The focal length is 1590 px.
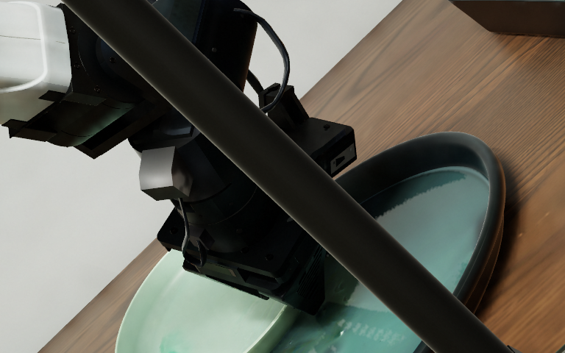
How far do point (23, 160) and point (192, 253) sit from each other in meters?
0.502

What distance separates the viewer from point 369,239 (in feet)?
2.282

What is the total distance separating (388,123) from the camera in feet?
4.142

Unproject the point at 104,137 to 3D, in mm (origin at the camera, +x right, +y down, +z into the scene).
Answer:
(-107, -23, 954)

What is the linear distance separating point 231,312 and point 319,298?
0.103m

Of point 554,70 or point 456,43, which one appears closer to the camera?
point 554,70

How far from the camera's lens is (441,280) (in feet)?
3.191

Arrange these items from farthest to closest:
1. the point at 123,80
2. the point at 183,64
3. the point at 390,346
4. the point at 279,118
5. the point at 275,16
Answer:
the point at 275,16 > the point at 279,118 > the point at 390,346 > the point at 123,80 > the point at 183,64

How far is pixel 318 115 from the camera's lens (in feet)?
4.653

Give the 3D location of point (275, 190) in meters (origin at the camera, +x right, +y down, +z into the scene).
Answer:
(-0.003, 0.006, 0.685)

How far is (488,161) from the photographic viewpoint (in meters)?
0.991

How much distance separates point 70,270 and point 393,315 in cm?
60.4

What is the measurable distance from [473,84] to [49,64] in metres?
0.413

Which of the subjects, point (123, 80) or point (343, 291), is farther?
point (343, 291)

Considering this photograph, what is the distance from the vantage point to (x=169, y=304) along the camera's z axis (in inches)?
48.14

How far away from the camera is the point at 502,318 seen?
0.887 metres

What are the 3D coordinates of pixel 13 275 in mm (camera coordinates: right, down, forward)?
(-257, 95, 1521)

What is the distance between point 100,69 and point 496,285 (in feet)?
0.852

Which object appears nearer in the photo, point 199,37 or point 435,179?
point 199,37

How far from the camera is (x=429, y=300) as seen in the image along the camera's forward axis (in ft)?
2.317

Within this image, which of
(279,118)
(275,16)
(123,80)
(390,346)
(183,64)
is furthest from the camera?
(275,16)

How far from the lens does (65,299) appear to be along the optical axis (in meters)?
1.534

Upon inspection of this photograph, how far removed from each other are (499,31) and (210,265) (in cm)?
32.9
